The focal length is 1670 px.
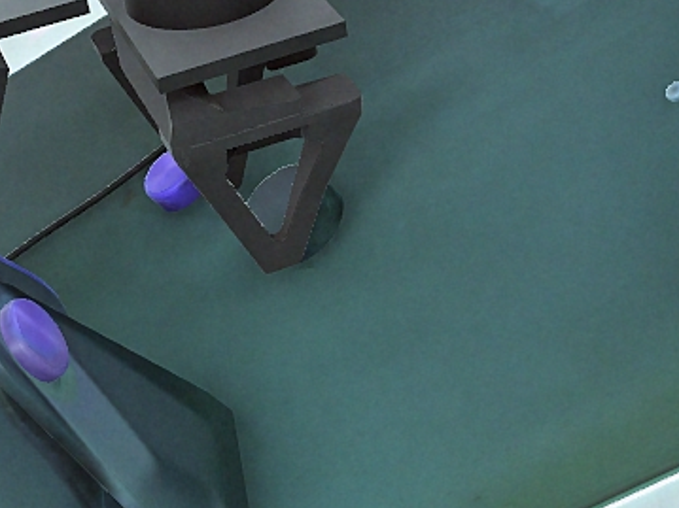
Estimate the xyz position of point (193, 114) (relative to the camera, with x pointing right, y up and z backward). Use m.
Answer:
(-0.048, 0.046, -0.547)

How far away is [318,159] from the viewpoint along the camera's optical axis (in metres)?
0.579

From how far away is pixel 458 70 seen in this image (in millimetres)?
652

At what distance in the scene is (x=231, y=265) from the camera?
665 millimetres

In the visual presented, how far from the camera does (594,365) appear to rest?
1.735ft

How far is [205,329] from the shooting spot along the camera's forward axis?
2.139ft

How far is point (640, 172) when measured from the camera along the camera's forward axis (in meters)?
0.565

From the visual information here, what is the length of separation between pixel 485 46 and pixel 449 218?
83 millimetres

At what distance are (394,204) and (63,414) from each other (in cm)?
17.5

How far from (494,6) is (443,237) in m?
0.112

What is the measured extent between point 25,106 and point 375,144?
9.76 inches

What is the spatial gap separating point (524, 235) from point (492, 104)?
0.070 metres

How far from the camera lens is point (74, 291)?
71.8 centimetres

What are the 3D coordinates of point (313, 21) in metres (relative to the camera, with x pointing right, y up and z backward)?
(-0.009, 0.077, -0.550)

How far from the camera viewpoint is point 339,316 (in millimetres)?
612

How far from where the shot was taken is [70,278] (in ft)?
2.379

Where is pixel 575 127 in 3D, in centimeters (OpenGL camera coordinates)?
(8.5, 4.5, -59.6)

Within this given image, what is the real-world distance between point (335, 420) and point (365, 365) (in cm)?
2.2
